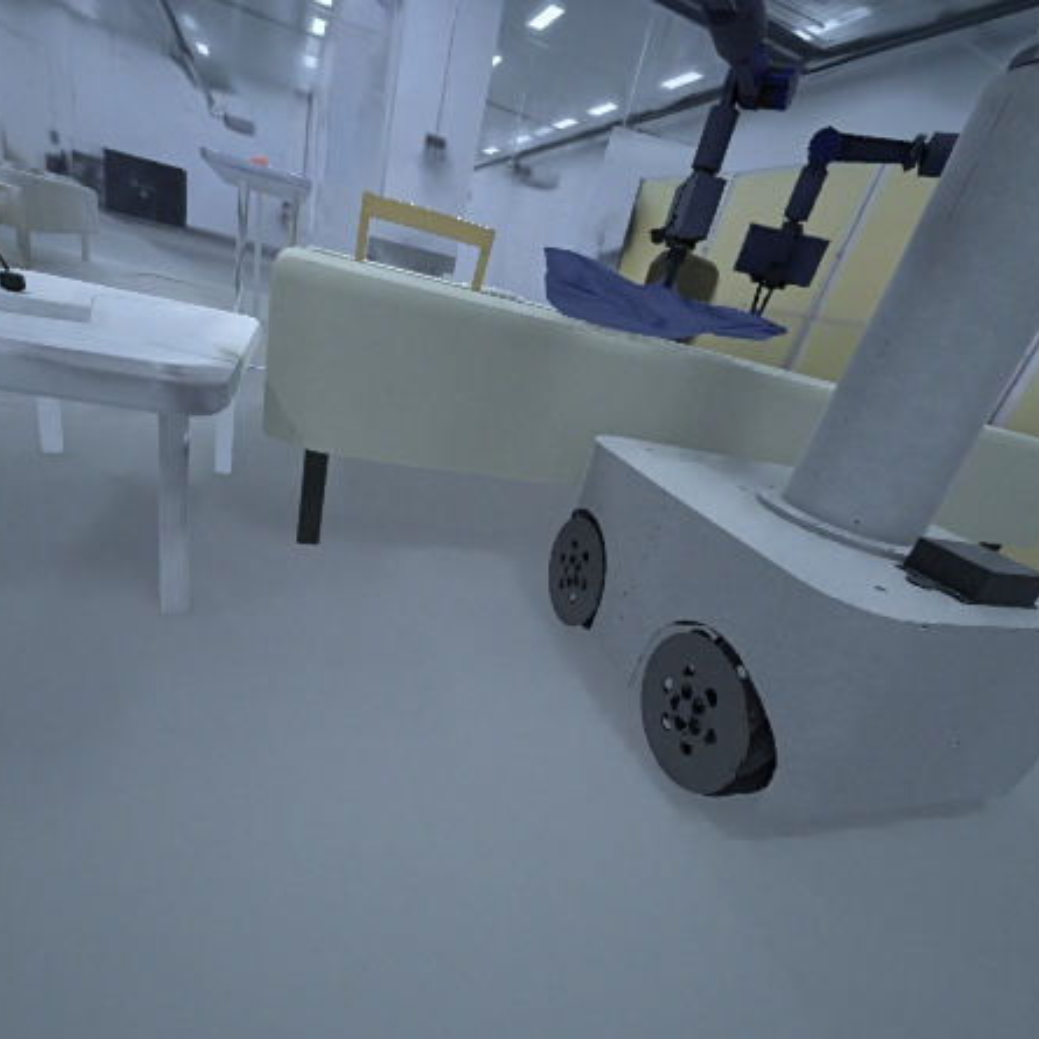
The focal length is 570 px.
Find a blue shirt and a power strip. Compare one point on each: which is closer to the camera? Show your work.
Blue shirt: pixel (577, 300), depth ≈ 113.2 cm
Power strip: pixel (64, 302), depth ≈ 75.3 cm
Comparison: 75.3 < 113.2
Closer: power strip
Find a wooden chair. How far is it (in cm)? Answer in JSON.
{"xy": [486, 234], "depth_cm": 200.8}
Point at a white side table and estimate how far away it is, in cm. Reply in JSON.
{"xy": [206, 360], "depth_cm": 74.0}
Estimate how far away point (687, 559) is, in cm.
70.2
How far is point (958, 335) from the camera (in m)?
0.634
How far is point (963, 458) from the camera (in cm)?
69.5
